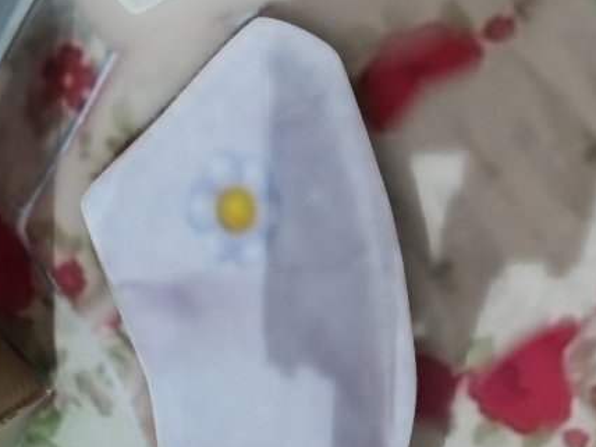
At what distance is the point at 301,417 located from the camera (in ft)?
0.445

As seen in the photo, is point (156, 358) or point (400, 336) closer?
point (400, 336)

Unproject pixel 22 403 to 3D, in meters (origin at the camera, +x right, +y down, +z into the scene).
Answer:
(-0.085, 0.053, 0.158)

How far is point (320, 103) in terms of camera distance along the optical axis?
135 mm

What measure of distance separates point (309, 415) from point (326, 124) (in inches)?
2.74

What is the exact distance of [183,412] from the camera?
15.1cm

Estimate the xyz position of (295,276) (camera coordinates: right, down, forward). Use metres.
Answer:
(-0.001, 0.013, 0.141)

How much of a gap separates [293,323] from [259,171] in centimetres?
3.8

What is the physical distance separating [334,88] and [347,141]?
0.043 ft

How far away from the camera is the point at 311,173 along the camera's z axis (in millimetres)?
137

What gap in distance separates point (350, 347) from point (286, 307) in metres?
0.019

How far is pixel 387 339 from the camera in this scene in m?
0.128

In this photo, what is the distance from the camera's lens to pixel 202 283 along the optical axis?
150 millimetres

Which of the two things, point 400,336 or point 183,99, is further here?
point 183,99

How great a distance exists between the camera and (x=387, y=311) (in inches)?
5.06

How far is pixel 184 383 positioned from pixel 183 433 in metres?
0.015

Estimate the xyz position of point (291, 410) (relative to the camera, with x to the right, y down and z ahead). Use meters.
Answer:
(-0.002, 0.046, 0.137)

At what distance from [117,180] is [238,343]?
55 millimetres

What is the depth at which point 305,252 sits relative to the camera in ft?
0.458

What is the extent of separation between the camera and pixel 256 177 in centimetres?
14.4
